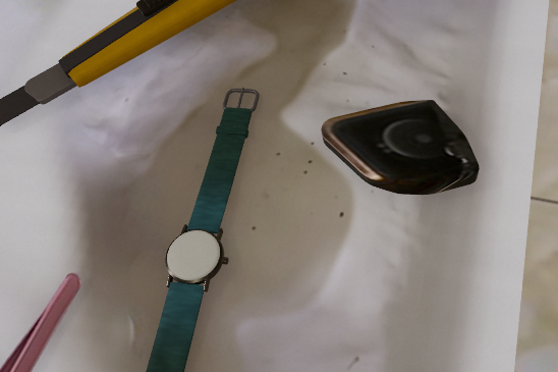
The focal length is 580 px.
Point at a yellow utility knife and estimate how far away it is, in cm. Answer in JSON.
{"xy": [138, 39], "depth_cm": 28.2}
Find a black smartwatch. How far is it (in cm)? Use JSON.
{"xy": [411, 156], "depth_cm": 23.6}
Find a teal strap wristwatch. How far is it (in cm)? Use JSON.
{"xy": [198, 250], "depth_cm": 22.9}
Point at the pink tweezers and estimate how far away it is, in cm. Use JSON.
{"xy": [51, 319], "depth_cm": 22.5}
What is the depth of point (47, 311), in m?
0.22
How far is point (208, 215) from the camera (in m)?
0.24
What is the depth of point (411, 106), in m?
0.25
